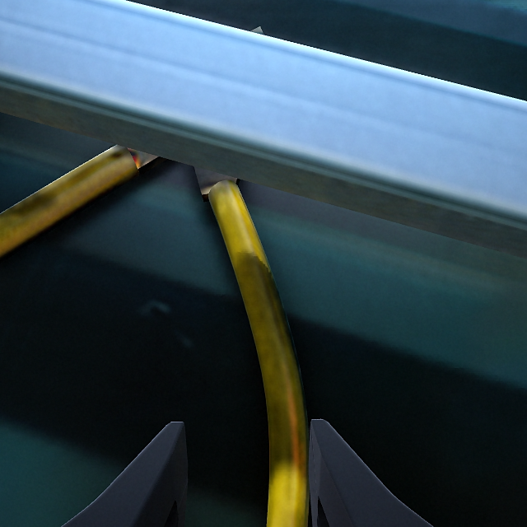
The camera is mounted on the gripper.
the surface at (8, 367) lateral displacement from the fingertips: Left 2.4 in
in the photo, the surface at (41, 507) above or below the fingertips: Below
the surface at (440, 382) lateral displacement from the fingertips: Right 1.9 in
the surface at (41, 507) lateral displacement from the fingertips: Left 1.9 in
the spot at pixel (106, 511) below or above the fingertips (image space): Below
